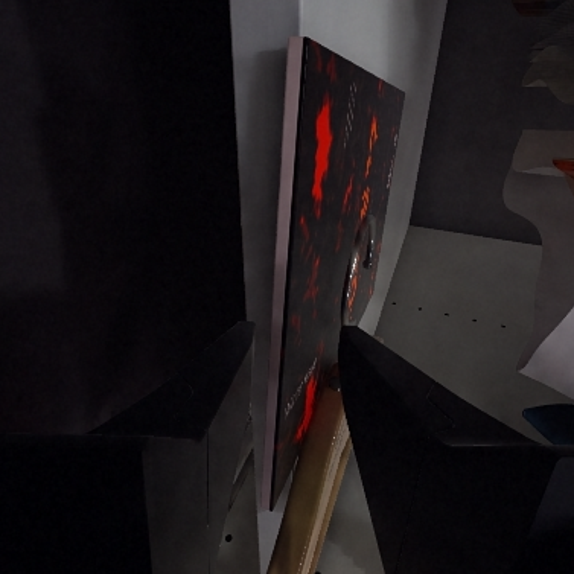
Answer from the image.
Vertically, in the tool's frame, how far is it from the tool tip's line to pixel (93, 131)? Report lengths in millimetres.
up by 49
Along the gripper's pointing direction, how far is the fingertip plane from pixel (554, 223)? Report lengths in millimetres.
238
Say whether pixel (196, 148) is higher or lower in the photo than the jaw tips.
higher
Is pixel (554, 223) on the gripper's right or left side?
right
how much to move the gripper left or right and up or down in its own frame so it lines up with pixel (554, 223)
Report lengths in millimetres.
right by 233, down by 34
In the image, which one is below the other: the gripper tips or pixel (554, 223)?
the gripper tips
